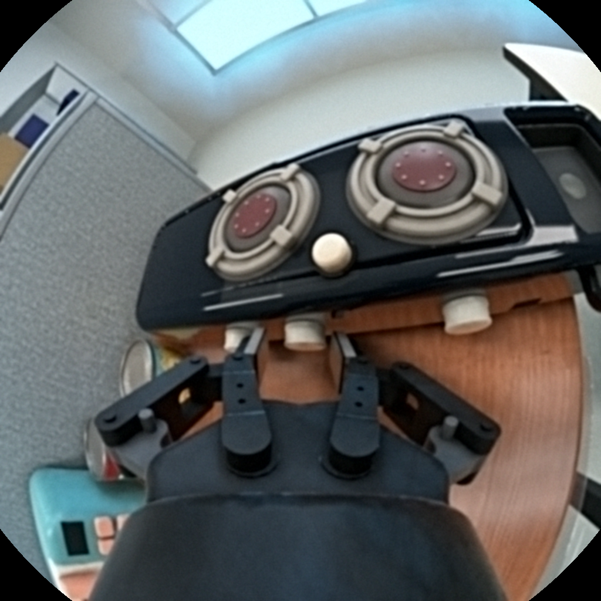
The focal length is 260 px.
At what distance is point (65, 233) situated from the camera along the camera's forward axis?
0.643ft

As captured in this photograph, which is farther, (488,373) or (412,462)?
(488,373)

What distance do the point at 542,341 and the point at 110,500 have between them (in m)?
0.363

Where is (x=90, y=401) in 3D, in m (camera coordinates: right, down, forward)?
(-0.236, 0.113, 0.209)

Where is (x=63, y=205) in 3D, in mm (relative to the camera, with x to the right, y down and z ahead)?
(-264, -106, 190)

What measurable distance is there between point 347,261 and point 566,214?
0.121 metres

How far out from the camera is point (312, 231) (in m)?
0.145

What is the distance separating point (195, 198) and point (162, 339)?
0.751ft

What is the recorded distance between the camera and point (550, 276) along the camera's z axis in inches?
3.27

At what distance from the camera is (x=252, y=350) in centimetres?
12.2

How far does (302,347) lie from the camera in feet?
0.513

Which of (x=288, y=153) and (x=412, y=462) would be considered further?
(x=288, y=153)

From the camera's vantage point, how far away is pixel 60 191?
184 mm

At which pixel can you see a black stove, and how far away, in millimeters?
(375,231), 124 millimeters

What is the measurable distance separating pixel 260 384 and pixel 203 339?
0.114 m

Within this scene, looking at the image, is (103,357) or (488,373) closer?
(488,373)

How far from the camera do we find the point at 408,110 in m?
1.164

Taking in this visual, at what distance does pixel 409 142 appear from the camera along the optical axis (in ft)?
0.429
